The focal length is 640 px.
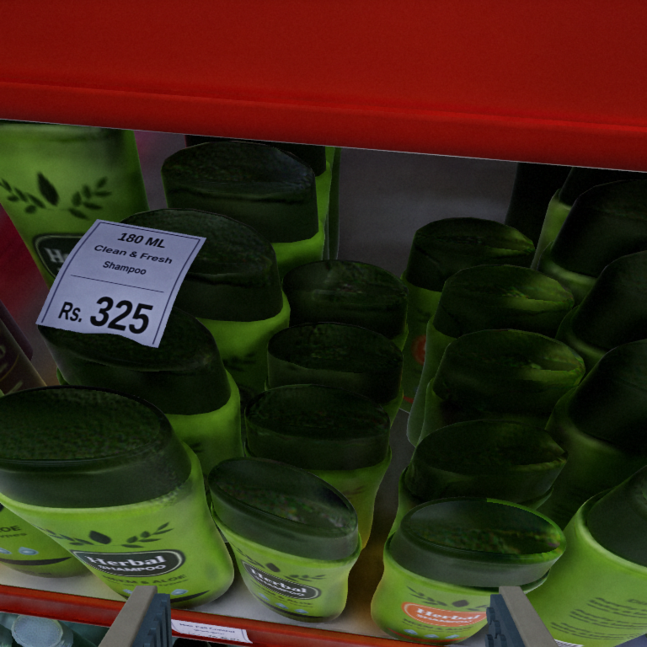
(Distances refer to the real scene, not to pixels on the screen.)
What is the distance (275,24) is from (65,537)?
0.665 feet

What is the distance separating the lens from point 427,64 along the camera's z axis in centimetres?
6.3

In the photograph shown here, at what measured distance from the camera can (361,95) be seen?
6.7 centimetres

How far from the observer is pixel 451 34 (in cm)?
6.1

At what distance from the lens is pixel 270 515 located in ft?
0.644

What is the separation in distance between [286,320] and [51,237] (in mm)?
120

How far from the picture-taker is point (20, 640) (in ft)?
1.590

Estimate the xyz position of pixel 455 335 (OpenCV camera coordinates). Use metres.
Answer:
(0.056, 0.005, 0.270)

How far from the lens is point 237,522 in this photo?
8.35 inches

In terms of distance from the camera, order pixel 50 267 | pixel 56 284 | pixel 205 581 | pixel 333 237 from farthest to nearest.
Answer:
pixel 333 237 > pixel 50 267 > pixel 205 581 > pixel 56 284

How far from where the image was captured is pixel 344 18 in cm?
6.1

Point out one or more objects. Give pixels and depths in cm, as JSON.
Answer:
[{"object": "white price label", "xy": [126, 289], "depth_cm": 20.6}, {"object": "medium green bottle", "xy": [154, 517], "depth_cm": 20.5}, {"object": "little green bottle", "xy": [297, 571], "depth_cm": 22.5}]

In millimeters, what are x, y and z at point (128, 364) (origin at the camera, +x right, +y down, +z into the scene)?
(-59, 12, 193)

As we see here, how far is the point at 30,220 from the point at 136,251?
0.093 metres

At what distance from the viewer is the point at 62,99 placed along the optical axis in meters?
0.069

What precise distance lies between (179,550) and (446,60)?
22.1 cm

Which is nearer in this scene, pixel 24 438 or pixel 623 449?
pixel 24 438

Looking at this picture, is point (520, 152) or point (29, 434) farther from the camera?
point (29, 434)
